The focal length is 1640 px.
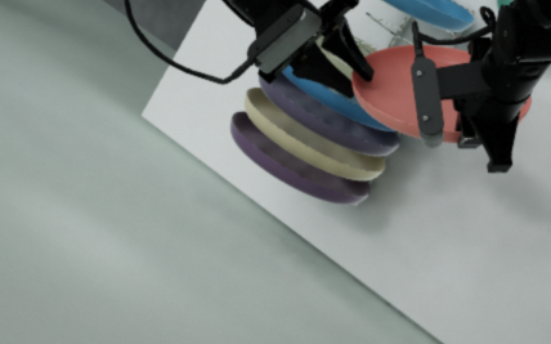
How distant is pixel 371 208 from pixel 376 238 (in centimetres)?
4.2

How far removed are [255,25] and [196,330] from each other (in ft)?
1.41

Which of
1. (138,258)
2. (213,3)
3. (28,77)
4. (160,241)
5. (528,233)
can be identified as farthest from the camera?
(213,3)

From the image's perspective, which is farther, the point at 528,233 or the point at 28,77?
the point at 28,77

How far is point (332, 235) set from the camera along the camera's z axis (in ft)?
6.95

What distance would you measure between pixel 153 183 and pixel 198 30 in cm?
43.4

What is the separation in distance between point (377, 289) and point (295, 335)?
44.0 centimetres

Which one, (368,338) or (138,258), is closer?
(138,258)

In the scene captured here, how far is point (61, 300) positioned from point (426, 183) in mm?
818

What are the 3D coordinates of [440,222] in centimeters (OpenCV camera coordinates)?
(20.4, 6.2, 202.0)

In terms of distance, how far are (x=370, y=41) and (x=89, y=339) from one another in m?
0.97

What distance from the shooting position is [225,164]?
7.405 feet

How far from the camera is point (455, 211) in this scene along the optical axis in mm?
2011

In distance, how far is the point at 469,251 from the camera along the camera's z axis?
1.99m

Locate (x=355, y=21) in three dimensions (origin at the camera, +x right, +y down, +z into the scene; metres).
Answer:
(0.107, -0.200, 2.172)

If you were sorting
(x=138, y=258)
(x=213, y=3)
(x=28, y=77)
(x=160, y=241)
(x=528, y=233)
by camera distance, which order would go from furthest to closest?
(x=213, y=3) > (x=28, y=77) > (x=528, y=233) > (x=160, y=241) > (x=138, y=258)

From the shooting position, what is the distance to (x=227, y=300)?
161.4cm

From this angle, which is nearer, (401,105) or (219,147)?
(401,105)

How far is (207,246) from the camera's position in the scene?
1800 mm

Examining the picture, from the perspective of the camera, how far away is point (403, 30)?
212.1 cm

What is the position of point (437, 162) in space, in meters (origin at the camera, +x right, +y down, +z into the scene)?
(0.202, -0.011, 2.043)

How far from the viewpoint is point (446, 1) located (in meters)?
2.08

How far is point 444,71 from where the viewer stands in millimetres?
1607
